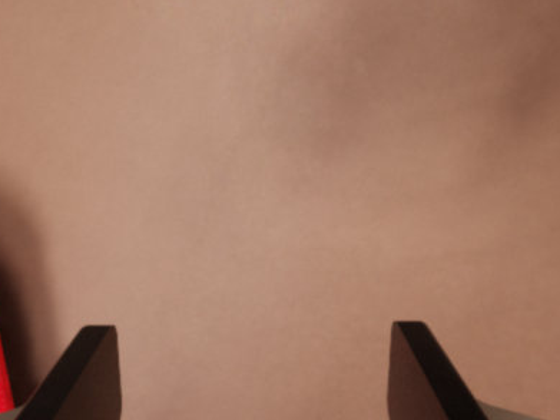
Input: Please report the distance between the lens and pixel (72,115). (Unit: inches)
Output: approximately 8.0 inches
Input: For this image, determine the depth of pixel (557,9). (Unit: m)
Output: approximately 0.168 metres
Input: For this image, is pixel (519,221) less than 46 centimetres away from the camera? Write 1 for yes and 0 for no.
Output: 1
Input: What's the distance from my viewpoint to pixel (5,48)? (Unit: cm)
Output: approximately 19.9 centimetres
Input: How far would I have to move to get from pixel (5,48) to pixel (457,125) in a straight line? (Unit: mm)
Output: approximately 175 millimetres
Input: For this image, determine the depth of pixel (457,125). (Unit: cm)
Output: approximately 18.2 centimetres
